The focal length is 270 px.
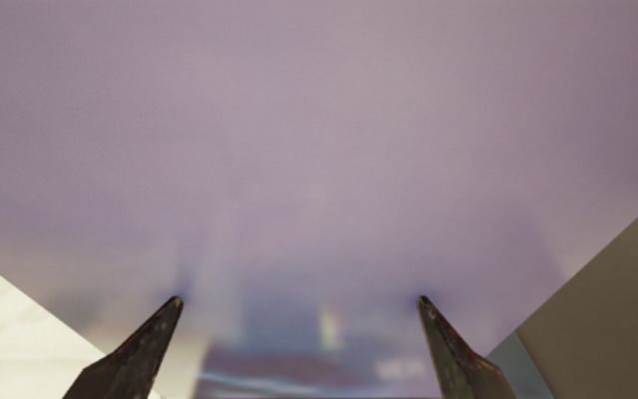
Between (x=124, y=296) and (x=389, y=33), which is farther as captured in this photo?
(x=124, y=296)

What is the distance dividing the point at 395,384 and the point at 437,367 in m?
0.121

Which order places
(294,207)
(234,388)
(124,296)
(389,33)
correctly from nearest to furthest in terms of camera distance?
(389,33) < (294,207) < (124,296) < (234,388)

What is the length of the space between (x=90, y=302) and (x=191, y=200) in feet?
0.278

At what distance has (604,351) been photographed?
277 millimetres

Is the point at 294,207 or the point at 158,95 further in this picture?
the point at 294,207

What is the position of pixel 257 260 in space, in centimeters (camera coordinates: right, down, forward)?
(-2.2, 2.2, 9.7)

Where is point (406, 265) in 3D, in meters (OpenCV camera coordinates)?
(0.032, 0.025, 0.100)

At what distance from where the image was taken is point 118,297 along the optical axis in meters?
0.113

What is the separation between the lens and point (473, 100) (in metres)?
0.060

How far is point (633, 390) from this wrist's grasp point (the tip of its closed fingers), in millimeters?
358

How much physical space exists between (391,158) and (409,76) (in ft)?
0.065

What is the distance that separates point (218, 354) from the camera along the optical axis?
15.5 centimetres

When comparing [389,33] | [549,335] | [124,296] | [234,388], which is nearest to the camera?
[389,33]

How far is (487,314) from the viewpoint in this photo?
0.125 metres

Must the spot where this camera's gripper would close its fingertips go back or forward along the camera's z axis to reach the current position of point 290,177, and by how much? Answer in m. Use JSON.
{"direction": "back", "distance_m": 0.053}

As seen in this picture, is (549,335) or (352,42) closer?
(352,42)

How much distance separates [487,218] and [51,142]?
0.121 metres

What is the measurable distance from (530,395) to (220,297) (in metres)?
0.292

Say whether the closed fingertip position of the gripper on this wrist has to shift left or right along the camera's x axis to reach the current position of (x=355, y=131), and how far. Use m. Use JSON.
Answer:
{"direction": "right", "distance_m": 0.017}

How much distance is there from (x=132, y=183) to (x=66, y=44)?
0.034 metres

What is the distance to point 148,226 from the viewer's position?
0.085 meters

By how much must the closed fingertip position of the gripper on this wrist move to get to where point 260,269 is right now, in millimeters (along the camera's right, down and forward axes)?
(-14, -10, -25)

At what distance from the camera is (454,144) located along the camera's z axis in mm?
67

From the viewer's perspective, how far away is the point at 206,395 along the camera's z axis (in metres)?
0.208

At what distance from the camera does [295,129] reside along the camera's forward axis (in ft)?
0.210

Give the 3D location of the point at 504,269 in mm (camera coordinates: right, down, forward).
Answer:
(70, 27, 101)
